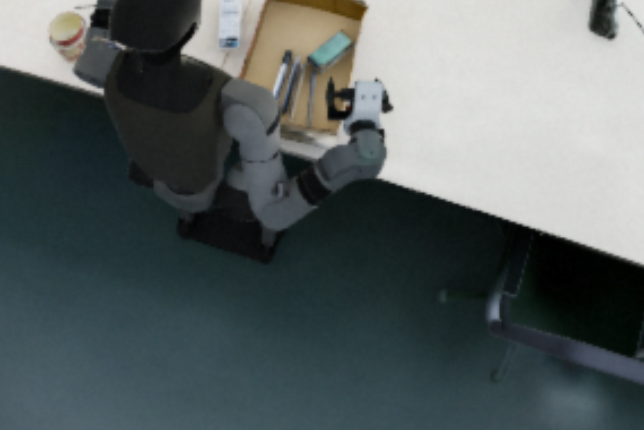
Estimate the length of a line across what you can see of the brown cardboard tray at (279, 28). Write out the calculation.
Physical size ≈ 23.4 cm
Opposite edges: (248, 51), (352, 75)
Size in the image = √((352 - 248)² + (75 - 51)²) = 107 px
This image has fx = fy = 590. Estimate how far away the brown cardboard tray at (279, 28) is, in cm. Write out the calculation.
Depth = focal length · physical size / size in the image = 590 · 23.4 / 107 = 129.0 cm
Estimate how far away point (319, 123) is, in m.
1.23
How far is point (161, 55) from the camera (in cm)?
82.7
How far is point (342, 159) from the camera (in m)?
0.95
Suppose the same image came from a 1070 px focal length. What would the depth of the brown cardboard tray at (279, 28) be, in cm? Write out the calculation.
Depth = focal length · physical size / size in the image = 1070 · 23.4 / 107 = 234.0 cm
